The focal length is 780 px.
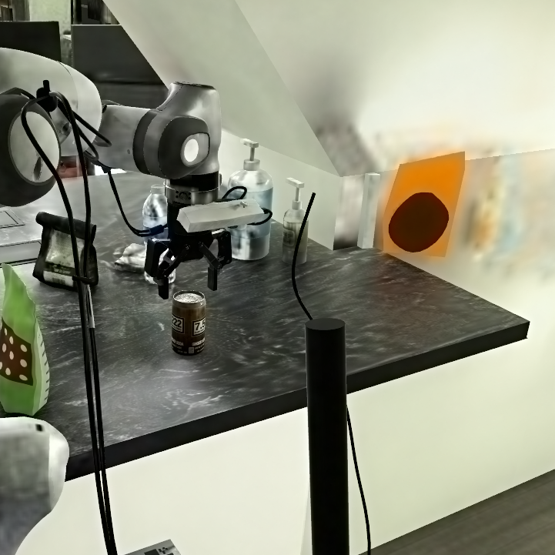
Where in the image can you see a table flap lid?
[20, 254]

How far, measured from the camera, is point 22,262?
168.1cm

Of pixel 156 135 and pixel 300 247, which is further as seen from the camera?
pixel 300 247

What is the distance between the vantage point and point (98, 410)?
698 millimetres

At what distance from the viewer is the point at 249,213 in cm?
120.8

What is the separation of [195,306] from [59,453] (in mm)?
575

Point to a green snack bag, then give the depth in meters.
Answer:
(15, 382), 1.128 meters

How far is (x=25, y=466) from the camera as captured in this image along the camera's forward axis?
2.364 feet

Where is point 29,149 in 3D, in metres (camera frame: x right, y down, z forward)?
(-0.233, -0.120, 0.724)

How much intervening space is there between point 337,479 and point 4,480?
31.8 centimetres

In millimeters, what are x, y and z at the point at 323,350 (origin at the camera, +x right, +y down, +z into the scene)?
(35, 55, 587)

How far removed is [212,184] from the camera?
122.0 cm

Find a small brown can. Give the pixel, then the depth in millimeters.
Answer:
[182,334], 1322 millimeters

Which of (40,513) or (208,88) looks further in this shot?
(208,88)

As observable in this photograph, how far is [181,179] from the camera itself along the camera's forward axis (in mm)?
1201

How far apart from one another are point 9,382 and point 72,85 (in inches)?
18.85

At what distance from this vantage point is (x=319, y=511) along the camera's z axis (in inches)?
24.48

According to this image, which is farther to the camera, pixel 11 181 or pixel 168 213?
pixel 168 213

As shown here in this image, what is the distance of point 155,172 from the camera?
111.6 cm

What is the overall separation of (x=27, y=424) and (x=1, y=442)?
34mm
